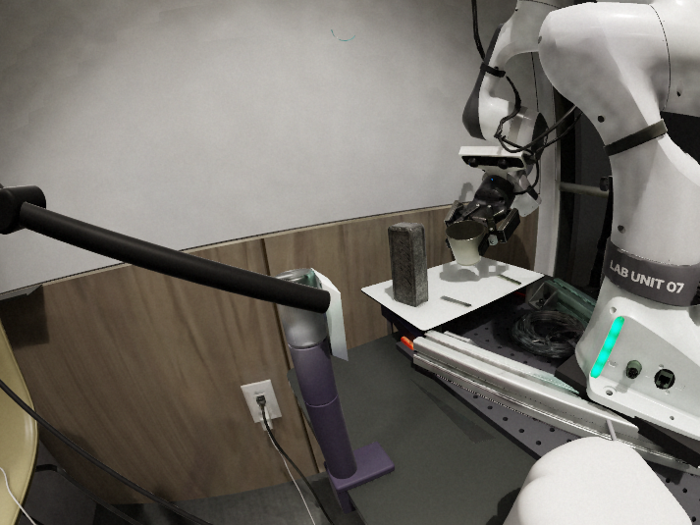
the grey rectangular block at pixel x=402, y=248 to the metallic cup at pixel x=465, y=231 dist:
16.1 centimeters
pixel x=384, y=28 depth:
61.4 centimeters
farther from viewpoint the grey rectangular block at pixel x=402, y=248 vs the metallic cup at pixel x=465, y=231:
the metallic cup
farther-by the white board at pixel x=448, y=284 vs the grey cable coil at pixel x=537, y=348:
17.0 centimeters
